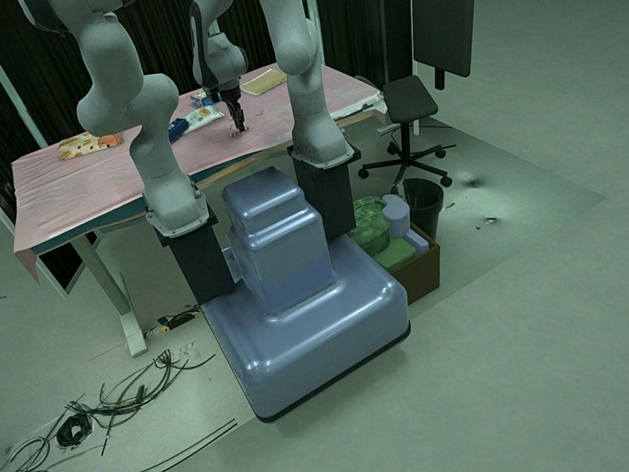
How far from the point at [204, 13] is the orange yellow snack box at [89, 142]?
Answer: approximately 81 centimetres
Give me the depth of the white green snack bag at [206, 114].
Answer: approximately 185 centimetres
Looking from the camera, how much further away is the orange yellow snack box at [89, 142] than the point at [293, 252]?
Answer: approximately 44 centimetres
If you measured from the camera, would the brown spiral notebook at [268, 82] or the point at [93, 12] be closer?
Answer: the point at [93, 12]
